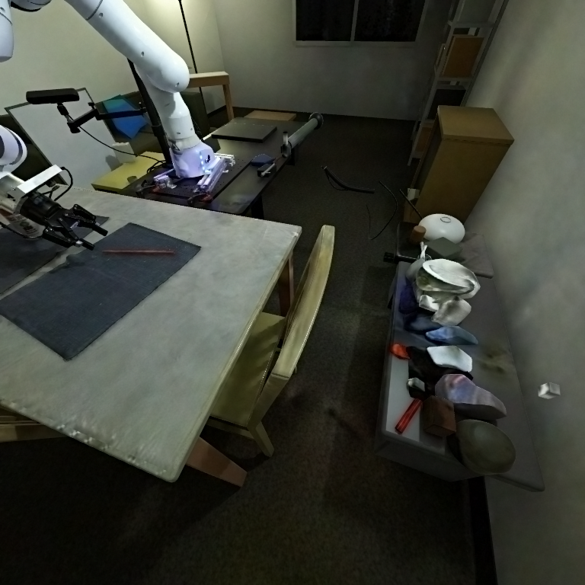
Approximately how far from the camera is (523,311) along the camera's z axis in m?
0.92

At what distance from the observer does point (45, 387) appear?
0.51 metres

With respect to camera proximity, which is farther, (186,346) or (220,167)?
(220,167)

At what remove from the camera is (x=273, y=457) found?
41.52 inches

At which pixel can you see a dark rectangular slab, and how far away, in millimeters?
[254,133], 1513 millimeters

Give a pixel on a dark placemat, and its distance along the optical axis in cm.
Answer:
(107, 283), 69.4 cm

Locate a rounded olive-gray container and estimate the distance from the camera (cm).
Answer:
(495, 448), 59.7 cm

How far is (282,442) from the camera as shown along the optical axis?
42.89 inches

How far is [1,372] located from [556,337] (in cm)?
143.8

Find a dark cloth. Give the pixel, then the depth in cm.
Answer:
[417,354], 85.9 cm

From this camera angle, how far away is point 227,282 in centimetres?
69.2

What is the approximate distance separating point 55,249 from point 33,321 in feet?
1.00

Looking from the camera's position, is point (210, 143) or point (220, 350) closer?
point (220, 350)

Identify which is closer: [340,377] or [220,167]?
[220,167]

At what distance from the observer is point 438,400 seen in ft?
2.30

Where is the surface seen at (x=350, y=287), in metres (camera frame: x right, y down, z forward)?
(0.395, -0.034, 1.686)

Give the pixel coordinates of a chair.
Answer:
(248,366)

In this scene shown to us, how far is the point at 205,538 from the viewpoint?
0.90m

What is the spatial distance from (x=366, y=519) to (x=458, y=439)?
56.1 centimetres

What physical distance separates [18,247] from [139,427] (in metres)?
0.80

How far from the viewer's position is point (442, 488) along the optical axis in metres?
0.98

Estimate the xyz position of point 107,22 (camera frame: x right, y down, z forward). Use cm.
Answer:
(-50.8, -73.9, 68.0)
